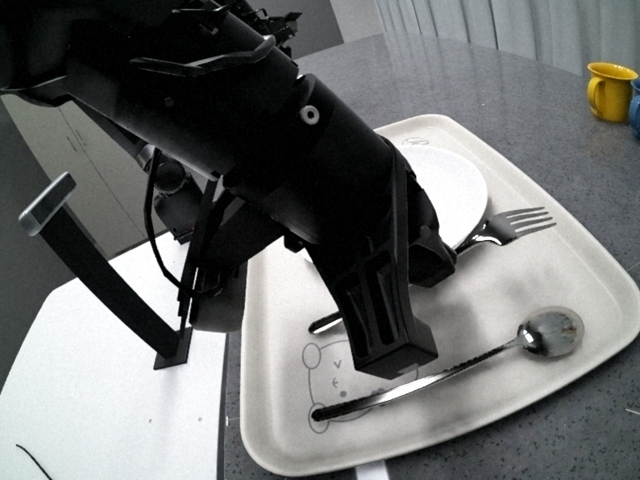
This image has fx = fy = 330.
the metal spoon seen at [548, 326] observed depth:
155mm.
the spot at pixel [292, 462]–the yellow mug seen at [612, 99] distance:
515mm.
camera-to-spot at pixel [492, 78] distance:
500mm.
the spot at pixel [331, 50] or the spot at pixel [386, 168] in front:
The spot at pixel [386, 168].
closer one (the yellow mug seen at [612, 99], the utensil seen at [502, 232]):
The utensil.
